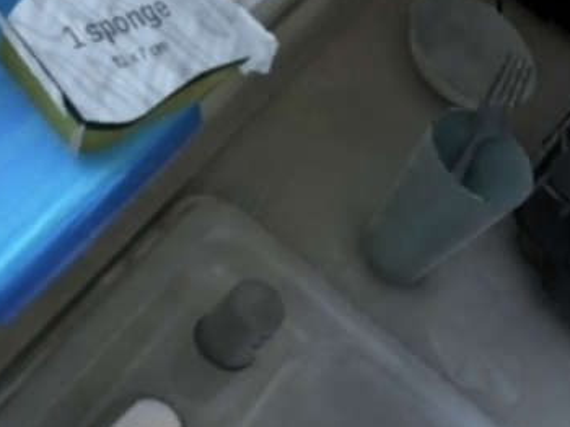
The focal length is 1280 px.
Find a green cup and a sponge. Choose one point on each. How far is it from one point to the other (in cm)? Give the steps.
Green cup: pixel (424, 222), depth: about 94.1 cm
Sponge: pixel (90, 87), depth: about 55.6 cm
Difference across the image: about 18.4 cm
Depth difference = 94.1 - 55.6 = 38.5 cm
Straight-line distance = sqrt(difference across the image^2 + depth difference^2) = sqrt(18.4^2 + 38.5^2) = 42.7 cm
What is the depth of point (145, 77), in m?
0.578
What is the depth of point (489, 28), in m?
1.201
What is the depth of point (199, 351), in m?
0.876
